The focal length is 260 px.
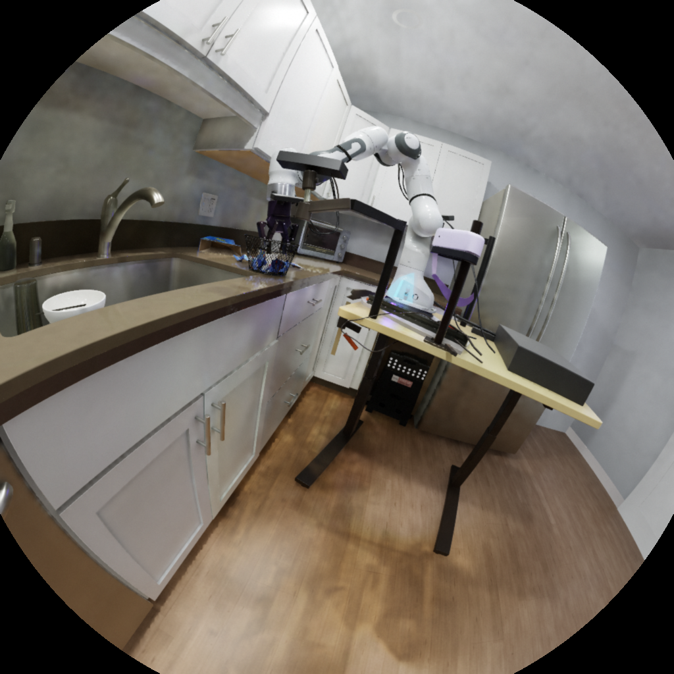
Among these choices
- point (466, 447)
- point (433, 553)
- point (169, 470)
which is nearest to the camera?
point (169, 470)

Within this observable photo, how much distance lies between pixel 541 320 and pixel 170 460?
190.9cm

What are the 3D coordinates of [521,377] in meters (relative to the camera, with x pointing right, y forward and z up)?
(0.592, 0.690, -0.130)

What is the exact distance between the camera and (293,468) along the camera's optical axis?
3.933 feet

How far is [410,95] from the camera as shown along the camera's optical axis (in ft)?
4.422

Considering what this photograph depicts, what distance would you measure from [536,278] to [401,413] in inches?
51.10

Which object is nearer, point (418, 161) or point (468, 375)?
point (418, 161)

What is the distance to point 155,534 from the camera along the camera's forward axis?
39.1 centimetres

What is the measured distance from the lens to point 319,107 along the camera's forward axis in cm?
98.2

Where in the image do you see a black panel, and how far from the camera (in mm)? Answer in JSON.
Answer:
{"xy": [396, 378], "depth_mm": 1728}

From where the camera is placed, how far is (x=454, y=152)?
1505mm

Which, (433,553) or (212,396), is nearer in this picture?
(212,396)

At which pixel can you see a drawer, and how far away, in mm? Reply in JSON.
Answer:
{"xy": [275, 415], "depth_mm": 1195}

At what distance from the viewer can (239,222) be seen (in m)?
1.368

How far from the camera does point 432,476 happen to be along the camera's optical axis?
1.355 metres

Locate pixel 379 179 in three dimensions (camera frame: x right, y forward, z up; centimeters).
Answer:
(31.7, 170.0, 117.8)

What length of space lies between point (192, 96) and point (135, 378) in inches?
36.71

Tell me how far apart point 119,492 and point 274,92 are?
4.011 feet

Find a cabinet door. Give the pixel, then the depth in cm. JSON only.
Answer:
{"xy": [264, 54], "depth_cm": 48.0}

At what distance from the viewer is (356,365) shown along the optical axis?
6.025 ft
